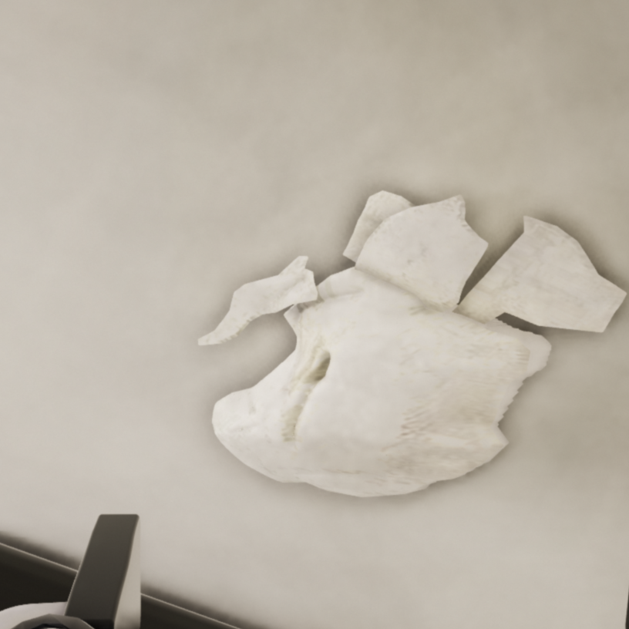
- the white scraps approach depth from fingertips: 5 cm
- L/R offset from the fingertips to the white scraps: right 2 cm
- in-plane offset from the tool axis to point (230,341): left 3 cm, then up 2 cm
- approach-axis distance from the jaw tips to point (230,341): 7 cm
